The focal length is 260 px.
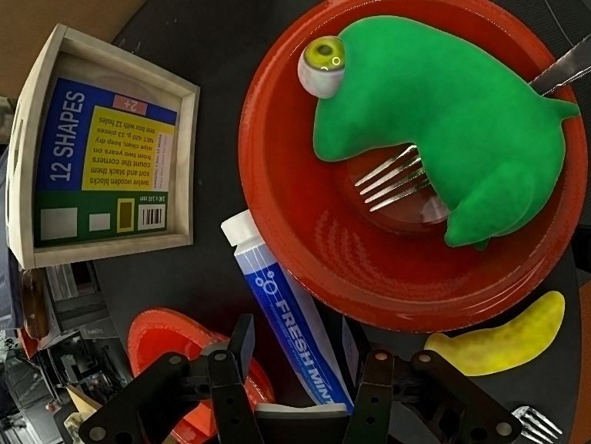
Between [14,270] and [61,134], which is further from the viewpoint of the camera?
[14,270]

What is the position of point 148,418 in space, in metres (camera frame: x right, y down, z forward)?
(-0.058, 0.077, 0.068)

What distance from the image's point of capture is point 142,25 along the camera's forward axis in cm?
24.4

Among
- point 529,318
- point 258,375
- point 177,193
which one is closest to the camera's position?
point 529,318

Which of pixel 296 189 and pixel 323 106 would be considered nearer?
pixel 323 106

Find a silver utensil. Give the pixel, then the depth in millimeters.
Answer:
[514, 411], 101 millimeters

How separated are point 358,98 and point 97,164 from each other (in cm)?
16.0

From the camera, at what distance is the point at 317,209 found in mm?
136

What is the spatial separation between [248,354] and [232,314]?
0.265ft

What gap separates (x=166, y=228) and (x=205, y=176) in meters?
0.05

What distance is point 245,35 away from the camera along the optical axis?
178 millimetres

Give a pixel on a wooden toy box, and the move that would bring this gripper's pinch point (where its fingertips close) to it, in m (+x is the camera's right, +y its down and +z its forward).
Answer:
(77, 175), offset (-0.138, -0.091, -0.025)

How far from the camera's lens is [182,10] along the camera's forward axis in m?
0.21

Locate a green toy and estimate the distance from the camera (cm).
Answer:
(502, 139), 6.6 cm

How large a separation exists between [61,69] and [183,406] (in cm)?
20.0

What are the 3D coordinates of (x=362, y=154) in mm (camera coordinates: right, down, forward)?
(40, -41, 148)

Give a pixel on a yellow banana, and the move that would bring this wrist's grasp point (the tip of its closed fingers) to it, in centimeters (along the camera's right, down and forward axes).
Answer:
(531, 333), offset (12.9, 0.0, -5.3)

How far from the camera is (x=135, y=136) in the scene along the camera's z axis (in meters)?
0.16

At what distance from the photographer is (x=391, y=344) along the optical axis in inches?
5.82

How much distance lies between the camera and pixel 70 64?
0.312 feet

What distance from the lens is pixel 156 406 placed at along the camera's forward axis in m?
0.07
